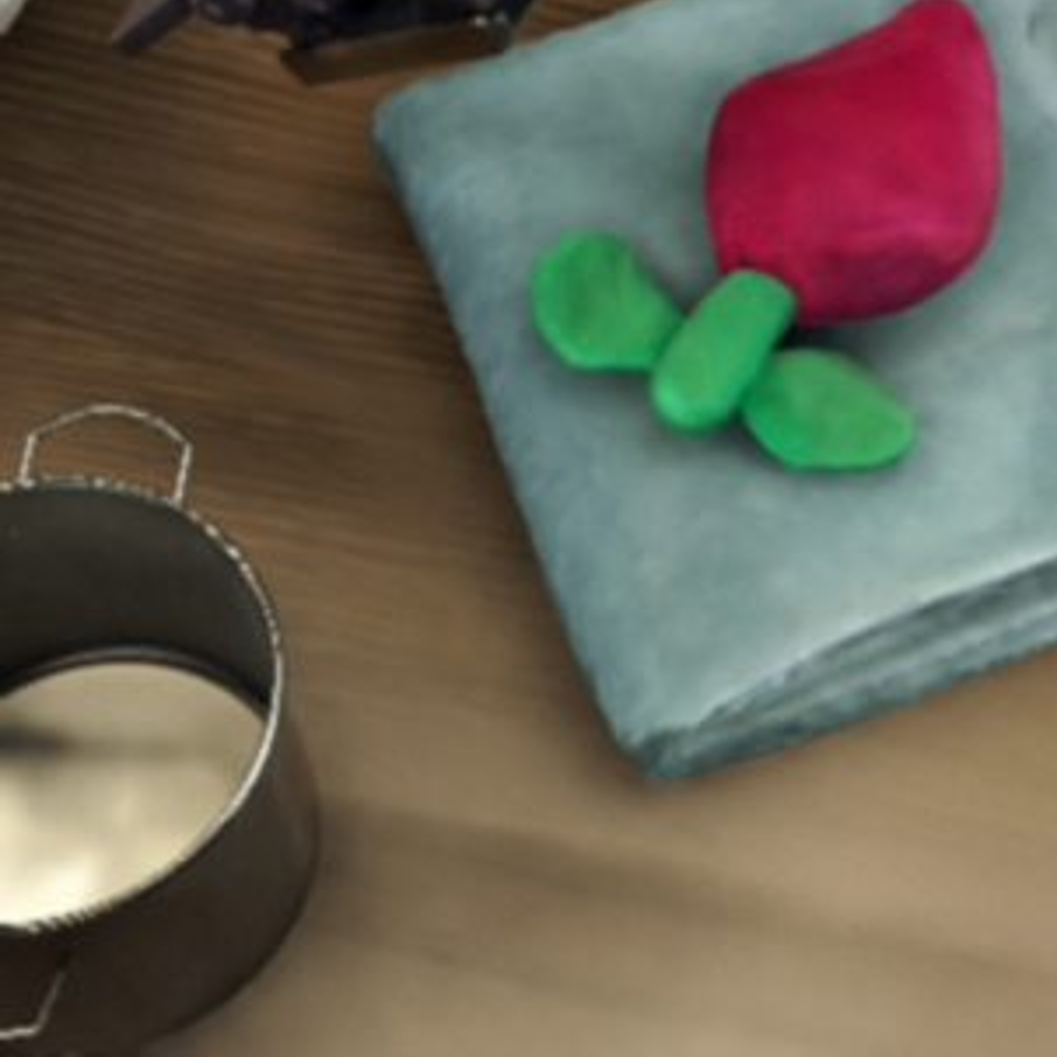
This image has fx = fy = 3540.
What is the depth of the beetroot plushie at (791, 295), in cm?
75.0
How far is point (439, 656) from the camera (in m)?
0.740
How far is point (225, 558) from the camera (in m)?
0.678
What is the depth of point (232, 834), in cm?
65.8
